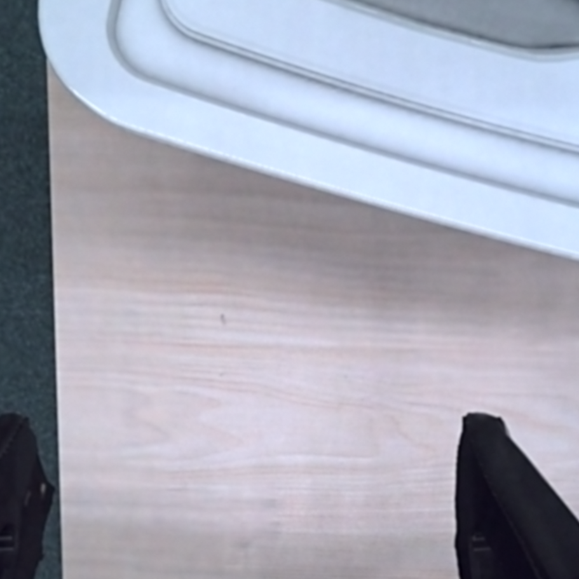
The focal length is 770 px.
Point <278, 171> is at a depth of 0.258 m.
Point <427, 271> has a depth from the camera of 0.403 m.
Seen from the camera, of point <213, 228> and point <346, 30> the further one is point <213, 228>.
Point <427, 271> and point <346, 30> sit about 0.179 m from each other.
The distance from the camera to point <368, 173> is 0.258 m.
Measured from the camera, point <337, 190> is 0.260 m away.
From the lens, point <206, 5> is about 0.248 m away.
